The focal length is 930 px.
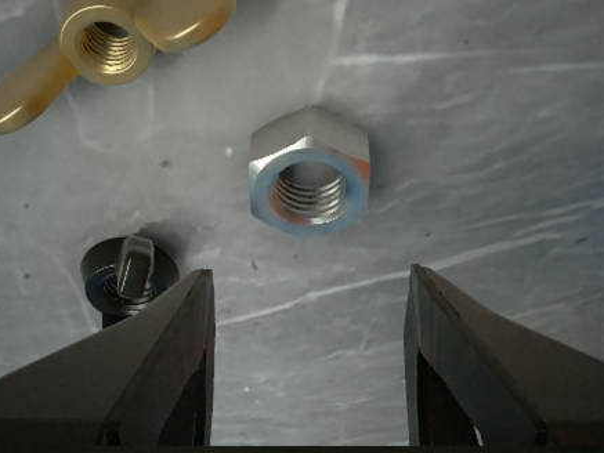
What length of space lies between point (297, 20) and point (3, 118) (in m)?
0.054

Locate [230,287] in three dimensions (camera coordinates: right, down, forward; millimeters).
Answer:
(-17, 14, 215)

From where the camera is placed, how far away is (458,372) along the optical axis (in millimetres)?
115

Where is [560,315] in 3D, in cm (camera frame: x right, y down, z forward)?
(6.1, 2.1, 22.0)

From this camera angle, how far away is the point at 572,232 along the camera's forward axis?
20.2 cm

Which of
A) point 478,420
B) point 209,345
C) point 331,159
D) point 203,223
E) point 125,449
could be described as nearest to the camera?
point 125,449

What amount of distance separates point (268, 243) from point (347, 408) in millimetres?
62

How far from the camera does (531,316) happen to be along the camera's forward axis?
220 mm

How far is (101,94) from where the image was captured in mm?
179

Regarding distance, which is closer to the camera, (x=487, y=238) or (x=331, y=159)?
(x=331, y=159)

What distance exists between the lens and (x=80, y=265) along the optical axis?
208mm

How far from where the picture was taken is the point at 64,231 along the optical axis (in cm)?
20.3

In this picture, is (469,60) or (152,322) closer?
(152,322)

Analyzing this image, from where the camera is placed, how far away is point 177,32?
144mm

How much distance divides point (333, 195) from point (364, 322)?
0.150 ft

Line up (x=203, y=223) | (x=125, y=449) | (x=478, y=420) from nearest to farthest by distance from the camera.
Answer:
(x=125, y=449) < (x=478, y=420) < (x=203, y=223)

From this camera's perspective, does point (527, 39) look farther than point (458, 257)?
No

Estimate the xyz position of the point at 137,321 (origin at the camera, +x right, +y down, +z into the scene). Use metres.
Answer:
(-0.021, 0.012, 0.121)

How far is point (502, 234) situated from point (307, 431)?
0.084 m

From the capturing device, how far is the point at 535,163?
19.0 cm

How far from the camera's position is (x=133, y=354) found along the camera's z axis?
10.6 centimetres

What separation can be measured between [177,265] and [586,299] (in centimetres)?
9.5
